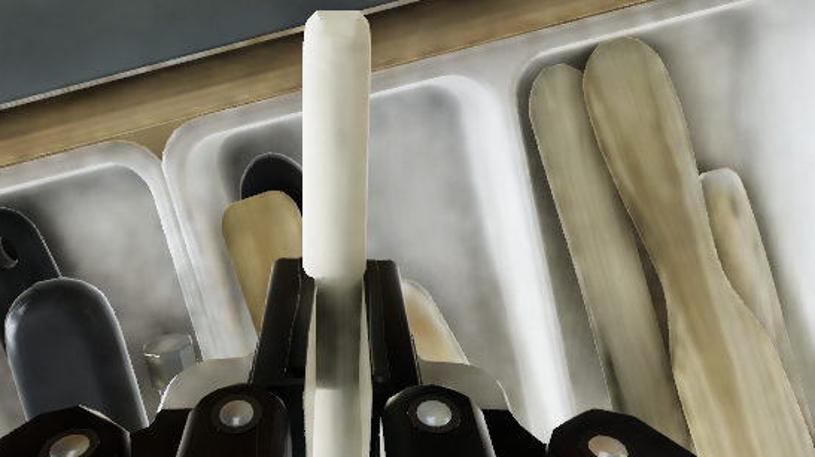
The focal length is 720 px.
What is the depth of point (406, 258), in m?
0.244
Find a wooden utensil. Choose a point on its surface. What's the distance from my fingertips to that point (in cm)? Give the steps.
Where the fingertips would meet: at (335, 305), depth ≈ 12.9 cm
Wooden utensil: at (636, 347), depth ≈ 23.2 cm
Forward = object depth - fingertip depth = 23.2 - 12.9 = 10.3 cm
Right of the fingertips ≈ 9.8 cm
Down from the fingertips ≈ 2.4 cm
Total distance = √(forward² + right² + down²) = √(10.3² + 9.8² + 2.4²) = 14.4 cm
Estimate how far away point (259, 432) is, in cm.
8.0
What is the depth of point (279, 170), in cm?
21.0
